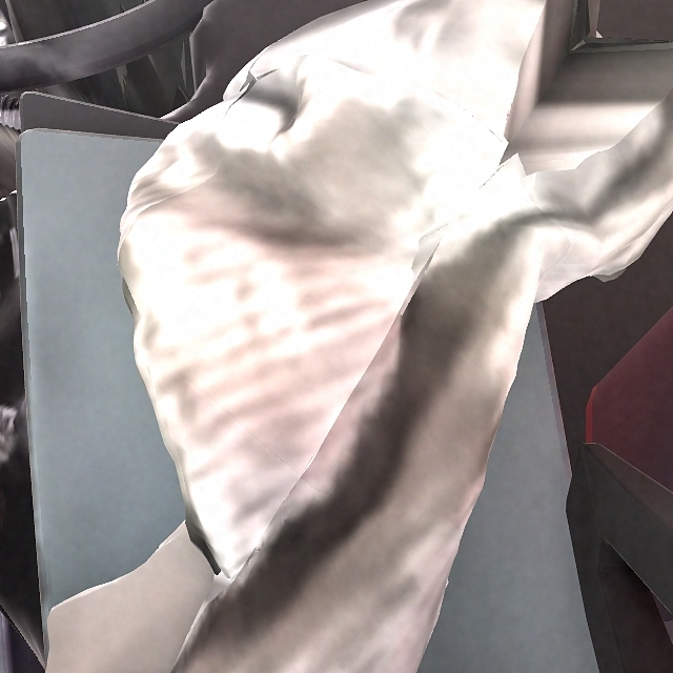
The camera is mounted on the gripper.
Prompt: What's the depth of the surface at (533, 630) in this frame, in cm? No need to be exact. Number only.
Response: 13

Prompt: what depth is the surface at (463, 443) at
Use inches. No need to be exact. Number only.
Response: 4

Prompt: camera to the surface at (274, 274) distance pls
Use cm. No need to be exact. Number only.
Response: 9

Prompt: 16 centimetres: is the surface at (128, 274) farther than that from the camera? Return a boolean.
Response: false

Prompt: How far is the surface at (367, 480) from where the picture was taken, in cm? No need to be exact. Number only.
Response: 9

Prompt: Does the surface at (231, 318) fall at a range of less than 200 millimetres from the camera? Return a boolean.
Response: true

